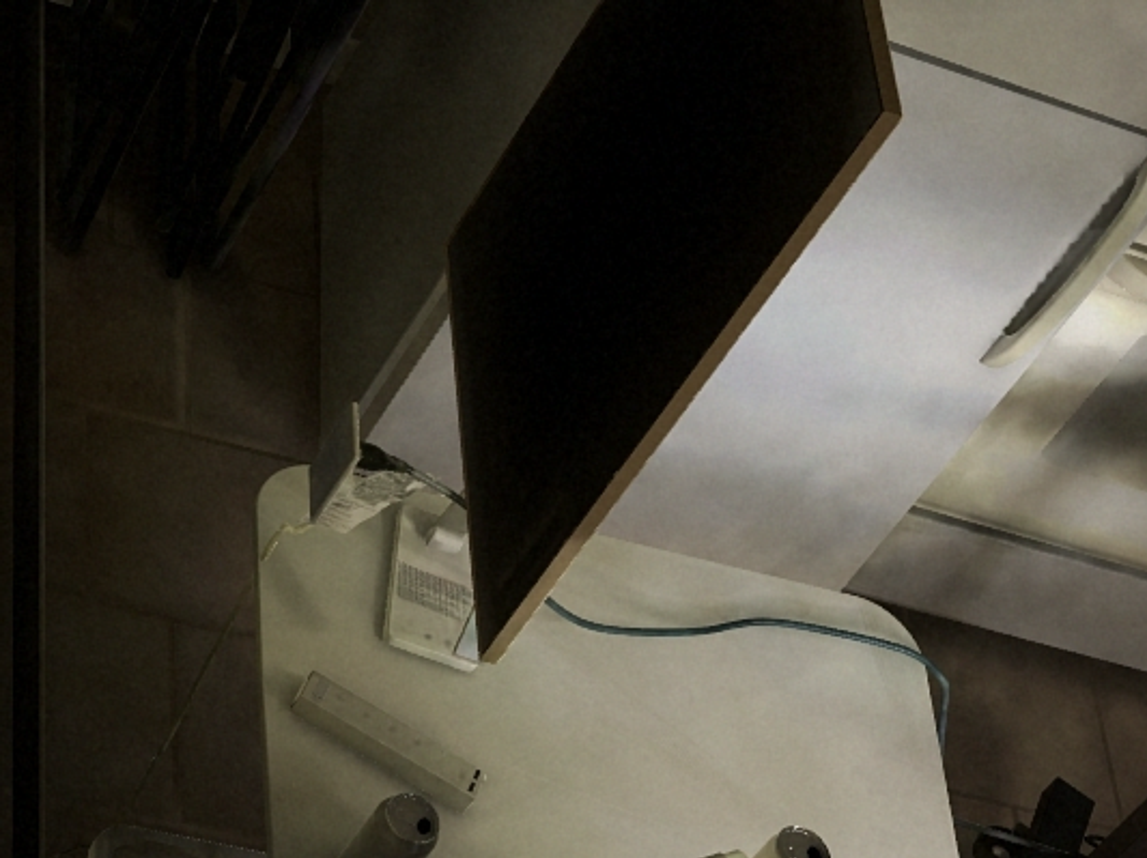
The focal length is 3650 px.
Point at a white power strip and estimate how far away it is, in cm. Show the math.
Pixel: (429, 760)
Opposite edges: (299, 689), (477, 794)
Span in the image = √((477 - 299)² + (794 - 689)²) = 207 px
Actual span ≈ 20.2 cm
Distance from the camera = focal length × actual span / span in the image = 3650 × 20.2 / 207 = 356.2 cm
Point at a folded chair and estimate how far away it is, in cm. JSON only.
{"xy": [74, 132], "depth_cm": 497.7}
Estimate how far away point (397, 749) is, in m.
3.557
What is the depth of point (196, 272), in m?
4.942
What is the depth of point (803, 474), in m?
4.766
